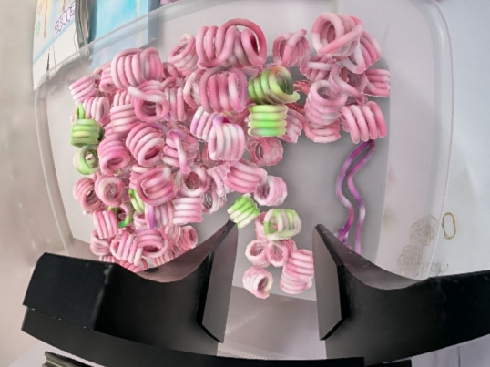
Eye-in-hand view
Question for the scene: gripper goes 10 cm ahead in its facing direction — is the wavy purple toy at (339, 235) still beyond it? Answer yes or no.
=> no
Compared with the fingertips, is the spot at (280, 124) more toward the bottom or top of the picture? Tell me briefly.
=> The spot at (280, 124) is nearer the top of the picture than the fingertips.
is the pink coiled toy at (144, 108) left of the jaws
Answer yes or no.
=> yes
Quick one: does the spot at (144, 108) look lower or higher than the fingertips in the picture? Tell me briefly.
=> The spot at (144, 108) is higher in the picture.
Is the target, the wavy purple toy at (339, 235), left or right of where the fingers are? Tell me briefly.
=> Relative to the gripper, the wavy purple toy at (339, 235) is on the right.
